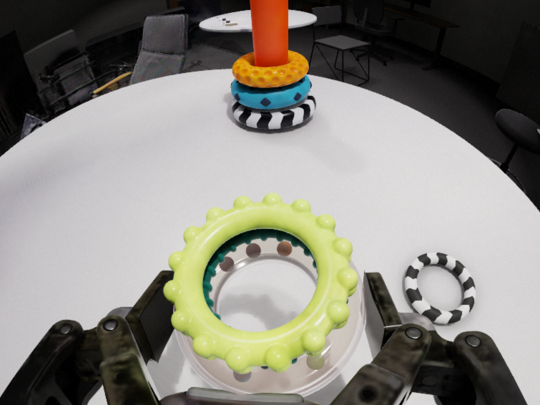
Right now, the blue ring at (x=300, y=89) is 0.25 m from the gripper tips.
In the wrist camera view, aligning the jaws with the orange yellow ring at (x=295, y=68) takes a move of 0.01 m to the right and 0.13 m up.
In this image, the depth of the orange yellow ring at (x=295, y=68) is roughly 0.28 m.
